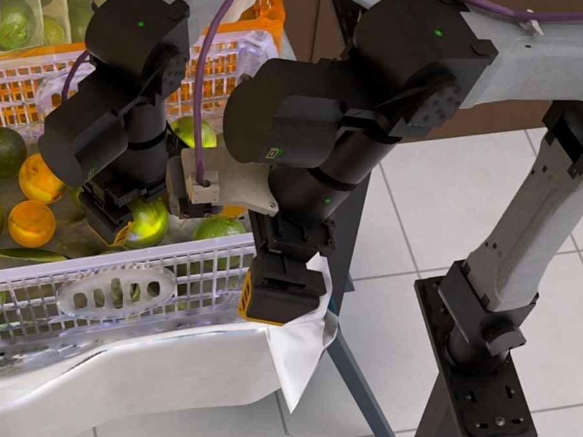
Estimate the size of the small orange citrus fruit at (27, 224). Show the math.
True span ≈ 5.2 cm
Edge pixels: (7, 224), (55, 224)
Span in pixels = 55 - 7 = 48 px
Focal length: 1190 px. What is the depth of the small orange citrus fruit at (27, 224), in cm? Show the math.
Distance from the camera = focal length × true span / span in pixels = 1190 × 5.2 / 48 = 128.9 cm
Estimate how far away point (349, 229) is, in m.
1.832
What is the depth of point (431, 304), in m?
1.316
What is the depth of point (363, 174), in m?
0.873
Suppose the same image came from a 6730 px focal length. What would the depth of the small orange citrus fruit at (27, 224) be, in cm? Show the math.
Distance from the camera = focal length × true span / span in pixels = 6730 × 5.2 / 48 = 729.1 cm
